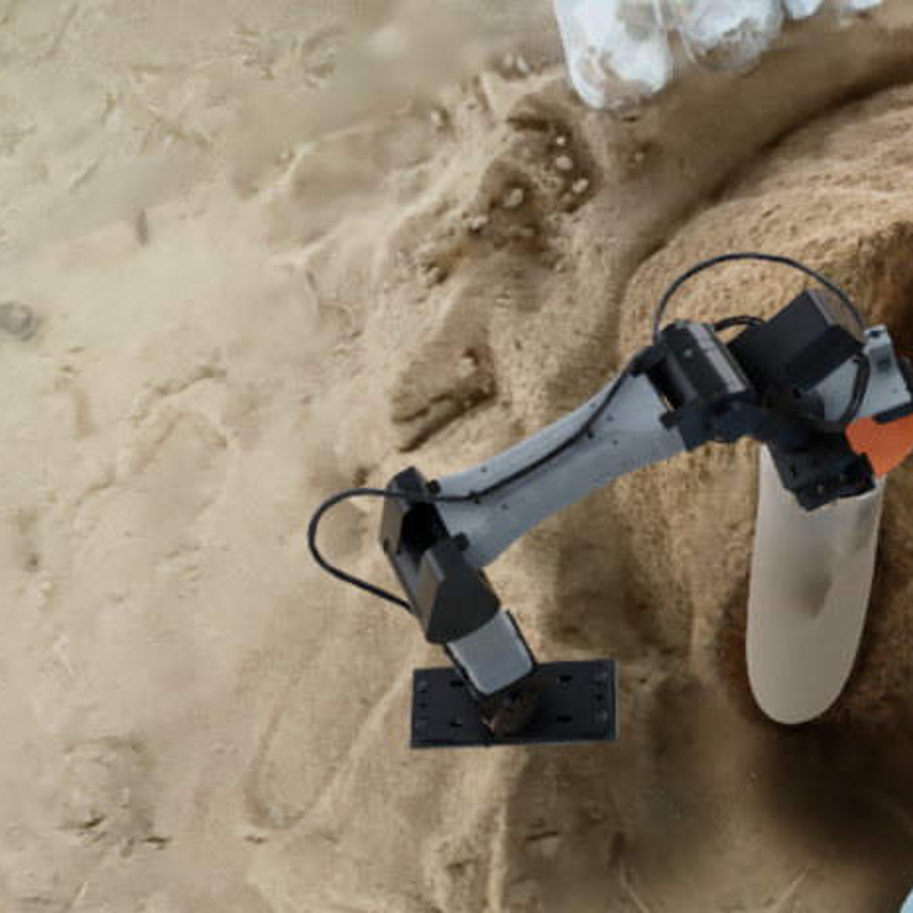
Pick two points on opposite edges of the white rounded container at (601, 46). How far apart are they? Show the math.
Actual size ≈ 12.6 cm
Edges: (561, 29), (658, 4)
Size in the image = √((658 - 561)² + (29 - 4)²) = 100 px
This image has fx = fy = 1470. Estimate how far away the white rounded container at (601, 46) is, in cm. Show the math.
Distance = focal length × actual size / size in the image = 1470 × 12.6 / 100 = 185.2 cm
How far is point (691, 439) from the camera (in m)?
1.079
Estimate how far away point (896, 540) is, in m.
1.442
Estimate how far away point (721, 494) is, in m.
1.539
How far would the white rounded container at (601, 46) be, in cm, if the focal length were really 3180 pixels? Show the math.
Distance = focal length × actual size / size in the image = 3180 × 12.6 / 100 = 400.7 cm
